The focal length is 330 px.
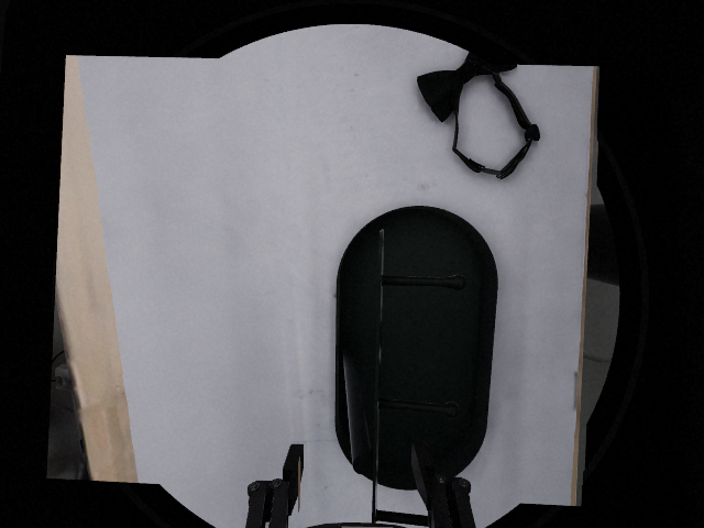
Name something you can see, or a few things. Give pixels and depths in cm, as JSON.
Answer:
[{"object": "black stand", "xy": [398, 380], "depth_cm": 36.3}, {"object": "black bow tie", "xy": [447, 92], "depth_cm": 31.4}]

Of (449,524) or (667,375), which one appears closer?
(667,375)

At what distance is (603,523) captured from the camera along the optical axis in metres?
0.01

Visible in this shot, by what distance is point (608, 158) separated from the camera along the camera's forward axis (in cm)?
1.4

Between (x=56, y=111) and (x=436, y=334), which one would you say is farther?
(x=436, y=334)

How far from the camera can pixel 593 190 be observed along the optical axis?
0.71 meters

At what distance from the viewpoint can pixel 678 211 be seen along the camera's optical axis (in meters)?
0.01

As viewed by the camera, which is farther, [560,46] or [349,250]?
[349,250]

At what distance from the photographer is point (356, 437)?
0.19 meters

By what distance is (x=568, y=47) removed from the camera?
0.01 meters

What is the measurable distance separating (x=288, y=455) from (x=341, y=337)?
18.3 cm

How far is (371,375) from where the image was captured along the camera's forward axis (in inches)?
14.26

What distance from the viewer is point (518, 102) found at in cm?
31.7

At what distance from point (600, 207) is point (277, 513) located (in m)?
0.60

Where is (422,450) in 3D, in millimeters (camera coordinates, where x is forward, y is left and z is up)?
(176, -38, -100)

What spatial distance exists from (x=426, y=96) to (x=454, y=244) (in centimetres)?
14.7

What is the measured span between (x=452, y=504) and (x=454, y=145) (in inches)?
11.21

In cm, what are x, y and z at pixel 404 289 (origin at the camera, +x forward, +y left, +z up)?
(34.9, -5.6, -2.7)
